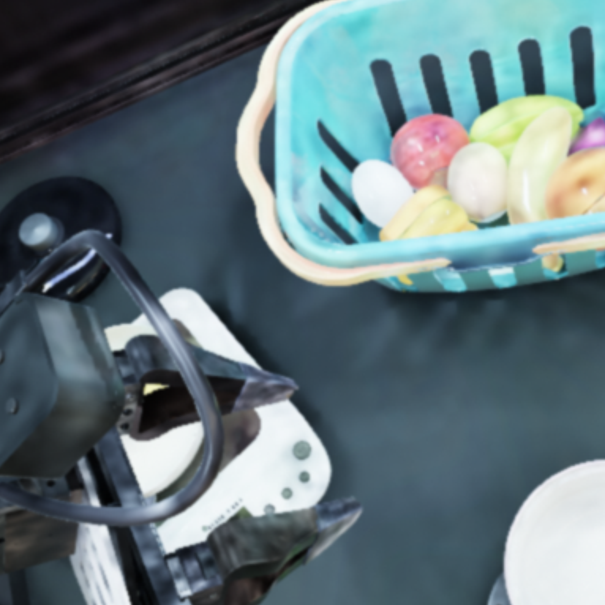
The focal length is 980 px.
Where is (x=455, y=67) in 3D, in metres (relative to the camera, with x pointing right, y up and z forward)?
(0.101, 0.155, 0.641)

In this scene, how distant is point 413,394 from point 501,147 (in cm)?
17.4

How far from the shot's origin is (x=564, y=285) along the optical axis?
630 mm

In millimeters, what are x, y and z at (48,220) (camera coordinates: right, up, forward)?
(-186, 60, 737)

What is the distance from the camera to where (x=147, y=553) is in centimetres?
37.1

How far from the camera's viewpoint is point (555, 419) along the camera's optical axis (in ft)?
1.963

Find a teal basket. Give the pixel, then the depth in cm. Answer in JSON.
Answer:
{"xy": [498, 10], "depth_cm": 59.9}

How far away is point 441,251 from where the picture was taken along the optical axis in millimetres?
524

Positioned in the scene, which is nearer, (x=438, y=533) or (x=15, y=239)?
(x=438, y=533)

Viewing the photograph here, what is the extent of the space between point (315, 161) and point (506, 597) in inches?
11.25

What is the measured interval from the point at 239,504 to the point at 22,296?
0.318 metres

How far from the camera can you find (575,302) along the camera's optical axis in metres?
0.624

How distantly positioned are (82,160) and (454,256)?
37.6cm

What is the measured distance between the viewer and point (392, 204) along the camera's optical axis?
652mm

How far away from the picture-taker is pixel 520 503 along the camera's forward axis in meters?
0.585

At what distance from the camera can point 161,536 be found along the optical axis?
0.611 meters

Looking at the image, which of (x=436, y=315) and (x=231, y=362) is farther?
(x=436, y=315)

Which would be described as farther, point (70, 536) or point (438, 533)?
point (438, 533)
